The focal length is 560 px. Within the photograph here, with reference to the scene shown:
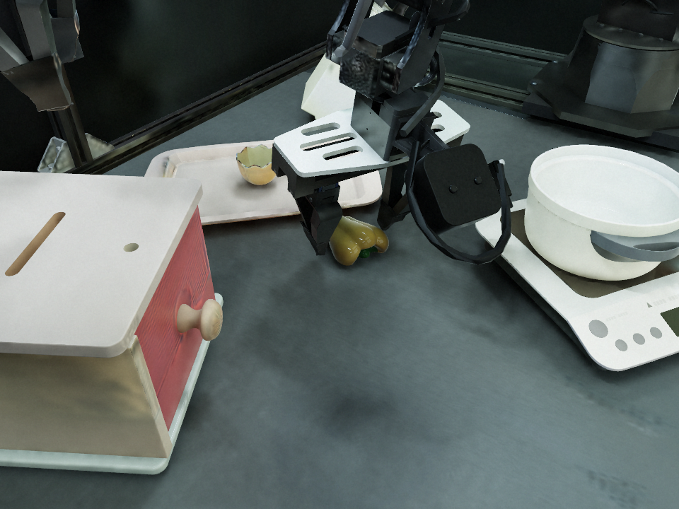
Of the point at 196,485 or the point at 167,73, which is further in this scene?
the point at 167,73

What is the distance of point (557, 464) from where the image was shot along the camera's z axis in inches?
12.95

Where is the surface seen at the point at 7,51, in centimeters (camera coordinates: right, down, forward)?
(-16.1, -9.9, 27.6)

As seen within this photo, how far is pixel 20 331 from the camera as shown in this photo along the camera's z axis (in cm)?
26.6

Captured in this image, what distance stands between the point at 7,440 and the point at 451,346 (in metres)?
0.28

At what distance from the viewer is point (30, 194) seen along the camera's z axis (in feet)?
1.18

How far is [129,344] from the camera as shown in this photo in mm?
270

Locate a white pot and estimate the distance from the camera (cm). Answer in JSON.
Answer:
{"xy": [601, 239], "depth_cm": 36.7}

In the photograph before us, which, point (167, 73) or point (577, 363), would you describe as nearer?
point (577, 363)

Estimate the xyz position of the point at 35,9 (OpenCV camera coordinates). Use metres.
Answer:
(-0.140, -0.113, 0.262)

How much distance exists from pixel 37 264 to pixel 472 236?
0.35 meters

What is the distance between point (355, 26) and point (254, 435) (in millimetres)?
244

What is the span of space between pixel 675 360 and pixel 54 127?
571mm

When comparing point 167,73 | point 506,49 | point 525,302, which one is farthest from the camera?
point 506,49

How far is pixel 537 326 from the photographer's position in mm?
418

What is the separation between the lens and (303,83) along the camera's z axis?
2.603 feet

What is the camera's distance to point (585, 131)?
67.6 cm

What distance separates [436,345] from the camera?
0.40 metres

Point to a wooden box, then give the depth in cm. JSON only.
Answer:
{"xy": [71, 289], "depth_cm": 28.9}

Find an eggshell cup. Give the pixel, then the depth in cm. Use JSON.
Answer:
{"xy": [249, 164], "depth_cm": 57.8}
